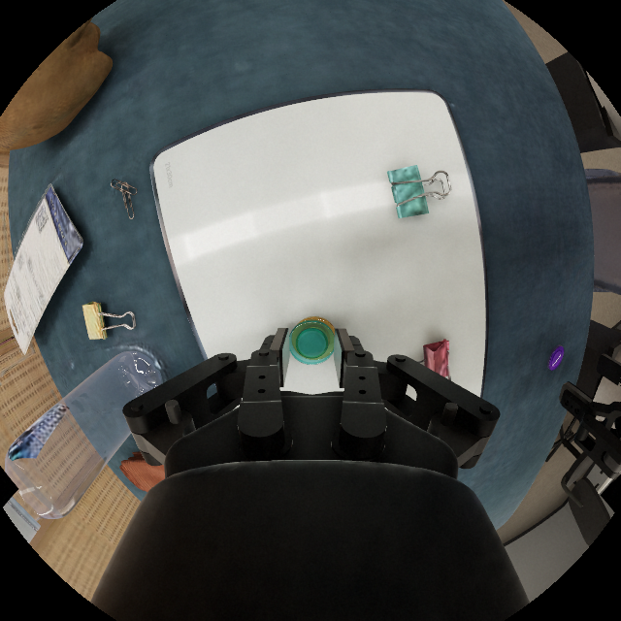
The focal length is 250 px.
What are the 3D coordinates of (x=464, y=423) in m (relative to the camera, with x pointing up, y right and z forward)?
(-0.039, 0.053, 0.070)

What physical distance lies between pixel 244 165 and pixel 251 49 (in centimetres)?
11.1

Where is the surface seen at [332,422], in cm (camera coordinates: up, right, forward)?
(-3.4, 0.7, 7.1)

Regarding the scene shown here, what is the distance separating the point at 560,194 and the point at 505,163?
0.087 metres

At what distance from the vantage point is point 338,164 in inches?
5.54

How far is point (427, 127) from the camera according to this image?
131mm

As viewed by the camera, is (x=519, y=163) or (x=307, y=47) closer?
(x=307, y=47)

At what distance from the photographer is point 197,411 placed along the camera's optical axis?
8.8 cm

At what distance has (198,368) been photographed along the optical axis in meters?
0.099

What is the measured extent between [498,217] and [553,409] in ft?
0.963

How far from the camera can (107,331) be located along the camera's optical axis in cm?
17.8

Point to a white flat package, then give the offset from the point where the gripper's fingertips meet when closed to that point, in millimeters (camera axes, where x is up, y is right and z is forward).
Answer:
(43, 266), offset (65, -258, -14)

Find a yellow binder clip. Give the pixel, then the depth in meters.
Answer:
(96, 317), 0.163 meters

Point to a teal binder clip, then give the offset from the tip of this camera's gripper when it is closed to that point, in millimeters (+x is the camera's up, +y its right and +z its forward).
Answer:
[401, 183], offset (100, 55, -20)

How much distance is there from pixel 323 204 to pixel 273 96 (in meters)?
0.091

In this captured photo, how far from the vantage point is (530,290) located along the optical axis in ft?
0.555

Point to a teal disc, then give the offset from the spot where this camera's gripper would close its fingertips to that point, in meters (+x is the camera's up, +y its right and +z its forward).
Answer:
[304,339], offset (0.004, -0.005, 0.003)

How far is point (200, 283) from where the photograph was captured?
0.162m

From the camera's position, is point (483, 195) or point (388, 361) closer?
point (388, 361)

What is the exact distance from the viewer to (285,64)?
12.1 cm

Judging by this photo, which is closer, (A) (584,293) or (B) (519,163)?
(B) (519,163)
